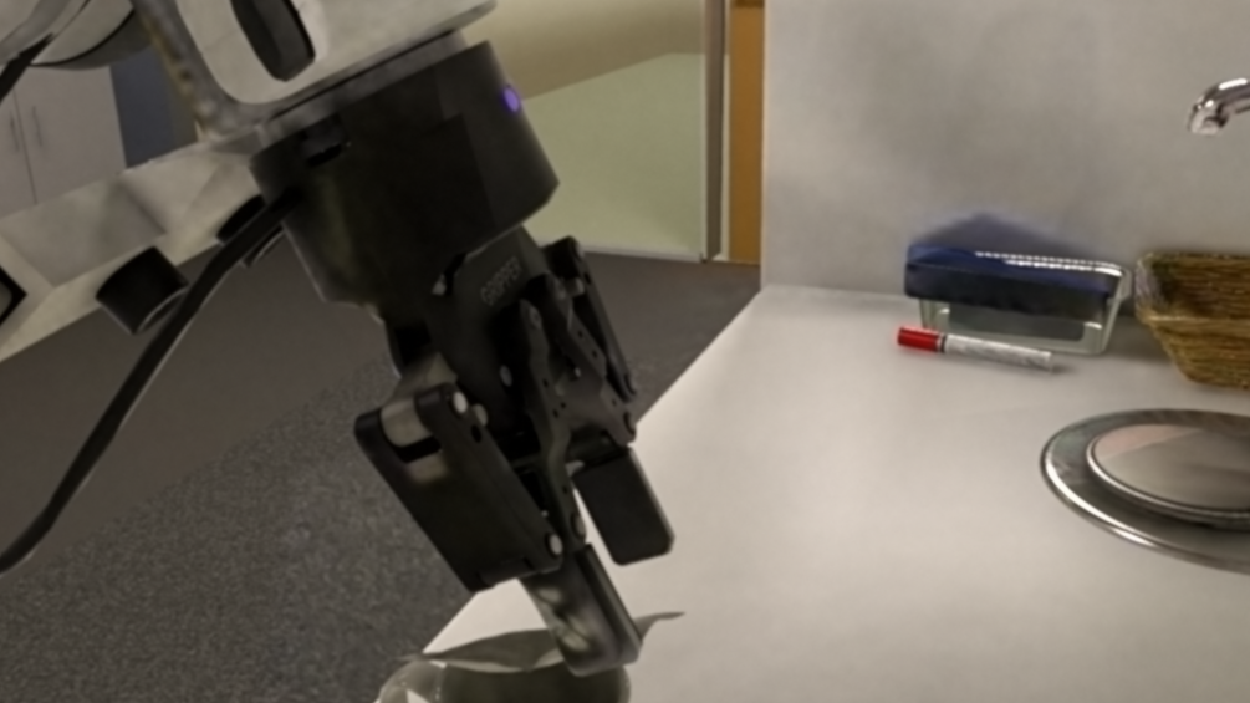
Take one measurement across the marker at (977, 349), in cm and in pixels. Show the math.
Actual size ≈ 12.6 cm
Edge pixels: (896, 334), (1053, 363)
Apparent size = √((1053 − 896)² + (363 − 334)²) = 160 px
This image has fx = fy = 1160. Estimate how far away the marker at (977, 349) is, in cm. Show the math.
Depth = focal length × actual size ÷ apparent size = 1160 × 12.6 ÷ 160 = 91.3 cm
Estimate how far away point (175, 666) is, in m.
2.105
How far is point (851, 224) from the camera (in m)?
1.107
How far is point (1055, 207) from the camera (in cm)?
102.5
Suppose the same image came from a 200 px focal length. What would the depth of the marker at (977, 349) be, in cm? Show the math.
Depth = focal length × actual size ÷ apparent size = 200 × 12.6 ÷ 160 = 15.8 cm
